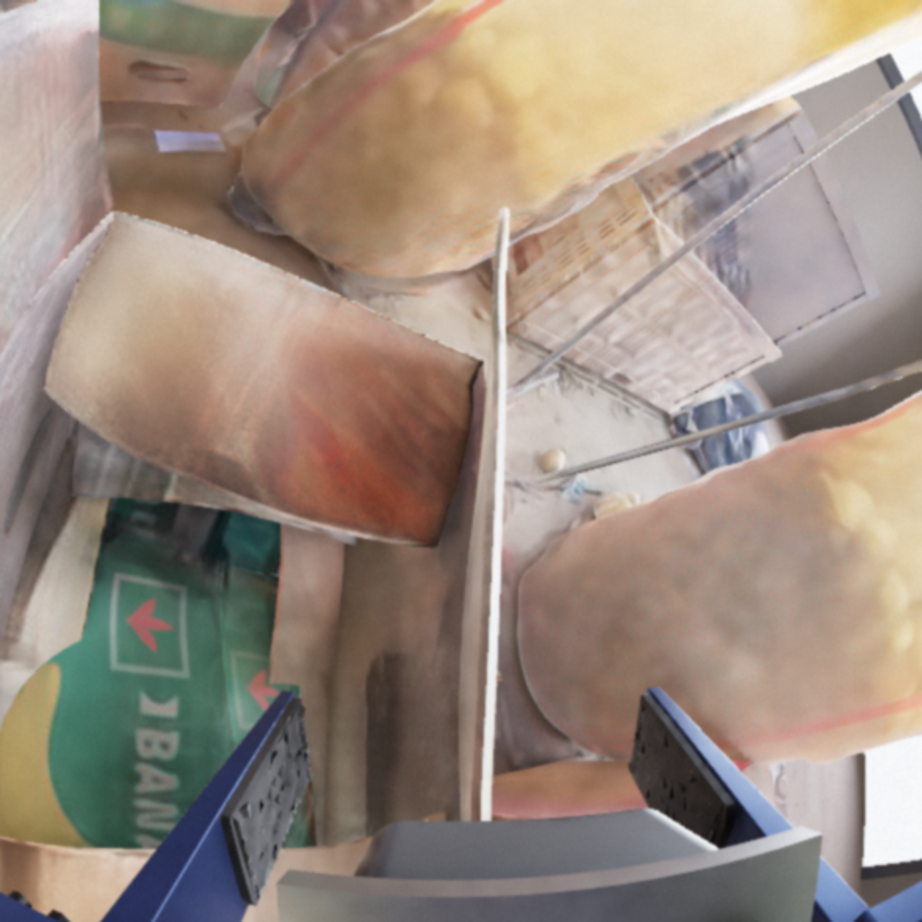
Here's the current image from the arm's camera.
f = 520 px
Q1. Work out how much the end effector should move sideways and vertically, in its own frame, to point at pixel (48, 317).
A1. Left 7.6 in / up 5.6 in

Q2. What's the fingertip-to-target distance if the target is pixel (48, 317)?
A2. 9.8 in

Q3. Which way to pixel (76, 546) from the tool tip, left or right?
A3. Left

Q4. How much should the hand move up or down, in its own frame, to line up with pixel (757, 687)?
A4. Down 4.0 in

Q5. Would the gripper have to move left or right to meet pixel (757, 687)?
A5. Right

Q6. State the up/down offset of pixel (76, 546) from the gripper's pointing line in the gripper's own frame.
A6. Up 0.5 in

